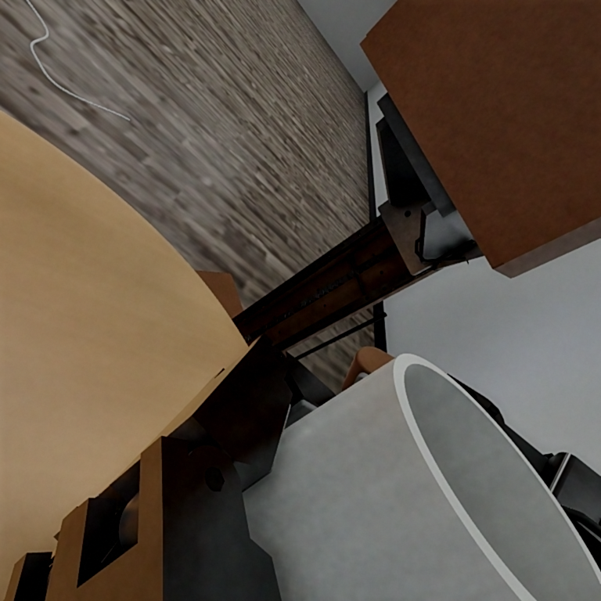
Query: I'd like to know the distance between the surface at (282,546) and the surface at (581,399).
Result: about 1.71 m
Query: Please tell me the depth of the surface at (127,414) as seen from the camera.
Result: about 0.30 m
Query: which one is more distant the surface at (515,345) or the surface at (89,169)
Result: the surface at (515,345)
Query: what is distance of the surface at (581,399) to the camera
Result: about 1.31 m
